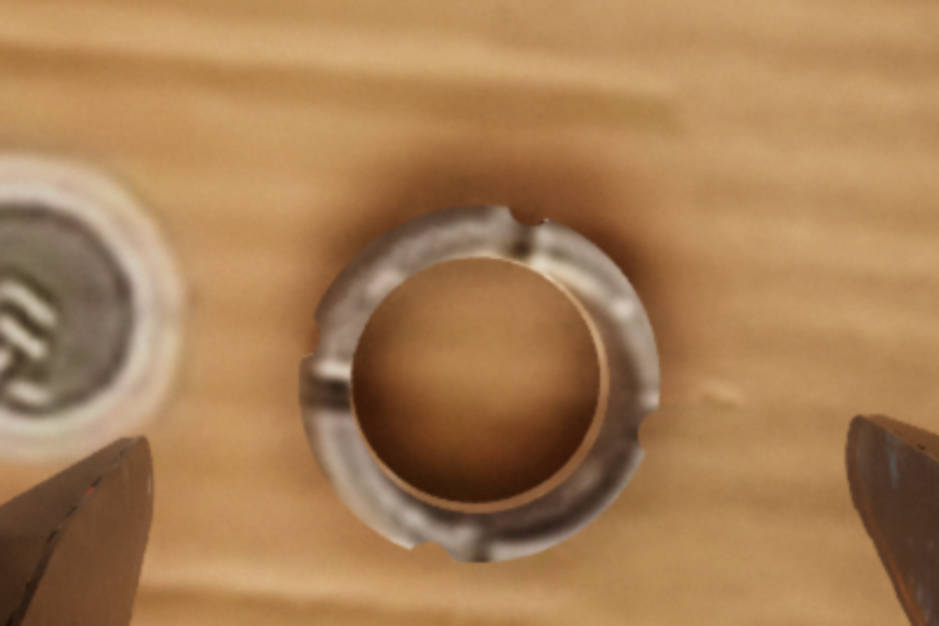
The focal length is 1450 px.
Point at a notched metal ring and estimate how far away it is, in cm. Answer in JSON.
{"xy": [427, 241], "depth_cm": 15.5}
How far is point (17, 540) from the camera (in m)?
0.095
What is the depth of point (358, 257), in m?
0.156
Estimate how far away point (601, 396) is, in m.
0.161
